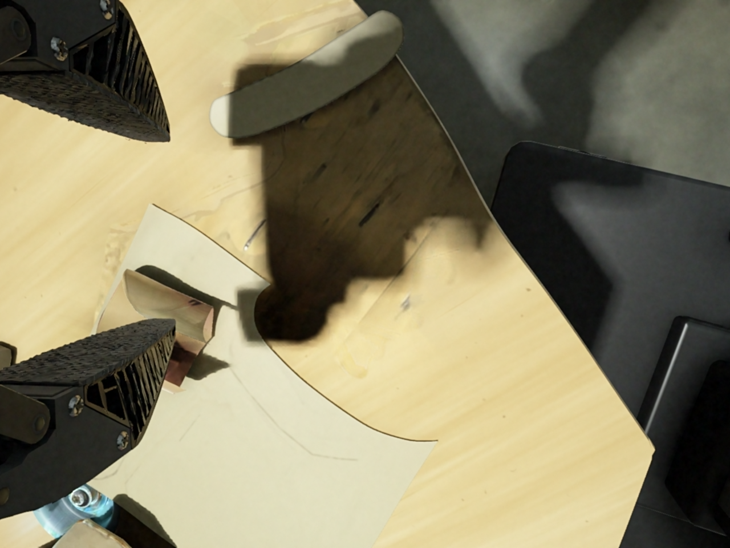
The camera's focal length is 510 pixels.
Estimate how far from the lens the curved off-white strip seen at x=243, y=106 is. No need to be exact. 23 cm.
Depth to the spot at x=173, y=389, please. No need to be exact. 22 cm.
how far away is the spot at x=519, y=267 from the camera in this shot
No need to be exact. 21 cm.
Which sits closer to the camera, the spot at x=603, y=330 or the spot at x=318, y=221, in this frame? The spot at x=318, y=221.
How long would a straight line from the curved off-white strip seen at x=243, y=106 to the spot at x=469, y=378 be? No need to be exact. 16 cm.
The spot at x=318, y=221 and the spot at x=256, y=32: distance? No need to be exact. 9 cm.
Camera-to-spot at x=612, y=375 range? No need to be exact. 67 cm.
